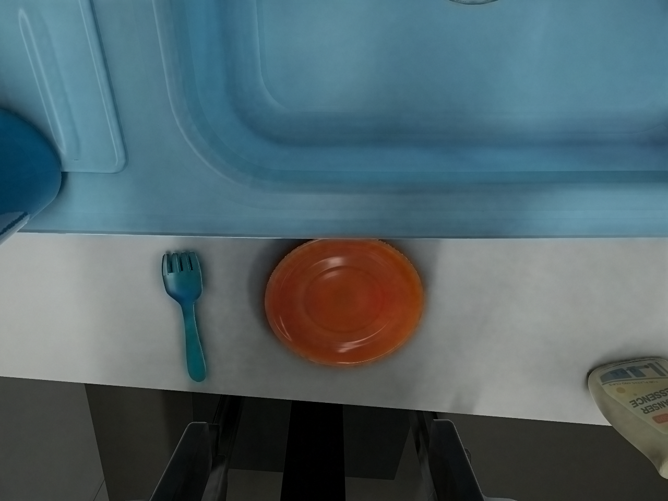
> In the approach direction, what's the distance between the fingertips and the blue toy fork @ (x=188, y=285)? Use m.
0.112 meters
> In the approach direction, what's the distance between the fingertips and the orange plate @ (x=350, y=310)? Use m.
0.119 meters
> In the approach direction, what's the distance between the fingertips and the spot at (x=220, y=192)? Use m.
0.006 meters
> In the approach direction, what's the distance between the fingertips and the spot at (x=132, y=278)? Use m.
0.119 meters
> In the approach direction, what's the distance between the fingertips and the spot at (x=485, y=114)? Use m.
0.061 meters
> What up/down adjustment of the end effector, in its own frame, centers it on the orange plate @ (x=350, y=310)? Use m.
down by 0.015 meters
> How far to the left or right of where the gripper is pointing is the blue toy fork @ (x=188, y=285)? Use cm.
left by 8.6 centimeters
